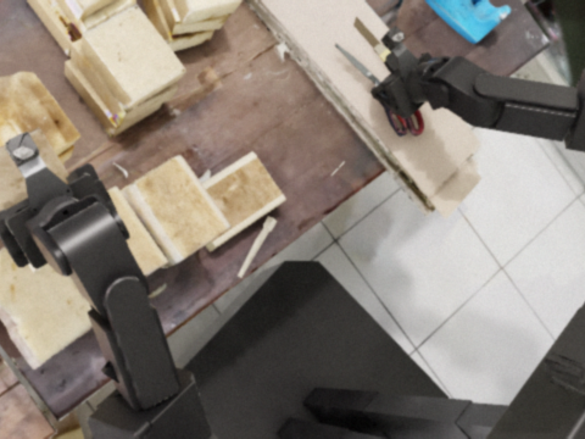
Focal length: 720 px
- How far from the camera would you say the speckled block at [134, 43] is? Reply in plain English.
- That's 107.0 cm.
- I need to know: is the beige rectangular block at [88, 72] over 180 cm from the camera? Write 1 for yes and 0 for no.
- 0
- How far apart, point to point, are the beige rectangular block at [88, 72] and the speckled block at [134, 43]? Reply in plain English.
- roughly 9.7 cm
- Tell me how far into the scene the spot at [335, 70] sits, measured from the camera. Reply in plain English.
- I'd estimate 129.3 cm.
